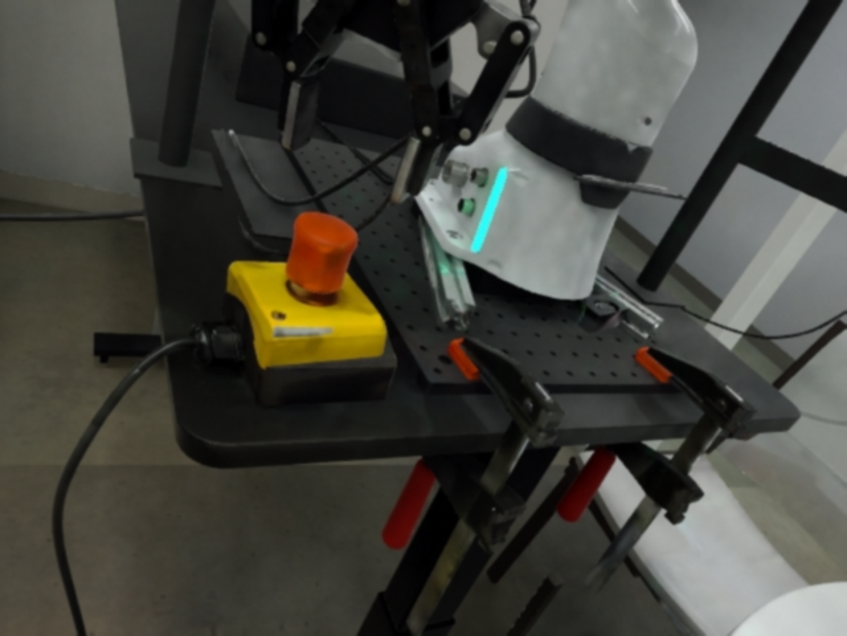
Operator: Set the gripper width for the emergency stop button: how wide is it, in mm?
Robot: Roughly 33 millimetres.
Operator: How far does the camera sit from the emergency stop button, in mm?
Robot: Somewhere near 333 millimetres.
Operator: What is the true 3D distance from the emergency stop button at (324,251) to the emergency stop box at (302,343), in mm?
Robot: Around 54 millimetres.
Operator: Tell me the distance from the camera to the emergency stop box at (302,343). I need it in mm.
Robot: Looks like 340 millimetres.
